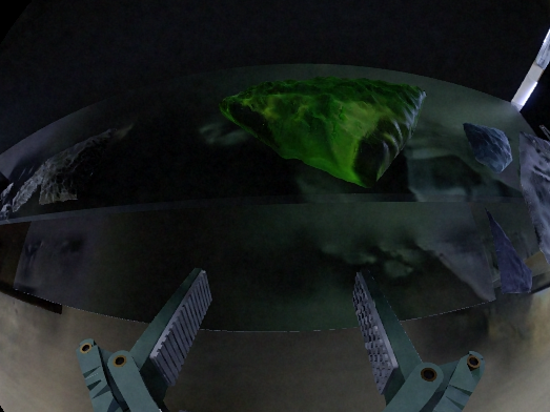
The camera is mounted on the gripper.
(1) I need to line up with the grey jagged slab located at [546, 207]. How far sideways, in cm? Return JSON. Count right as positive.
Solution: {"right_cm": 39.0}
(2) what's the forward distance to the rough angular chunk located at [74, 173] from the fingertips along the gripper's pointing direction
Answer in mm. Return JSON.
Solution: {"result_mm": 131}
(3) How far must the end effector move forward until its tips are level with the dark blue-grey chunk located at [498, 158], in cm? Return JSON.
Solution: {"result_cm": 13.9}
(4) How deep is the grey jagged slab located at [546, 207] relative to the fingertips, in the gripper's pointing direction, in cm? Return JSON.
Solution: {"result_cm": 9.0}
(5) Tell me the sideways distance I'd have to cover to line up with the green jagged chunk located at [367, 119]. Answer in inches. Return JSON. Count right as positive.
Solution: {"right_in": 2.7}
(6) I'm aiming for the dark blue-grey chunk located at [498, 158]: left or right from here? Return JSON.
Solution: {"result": "right"}
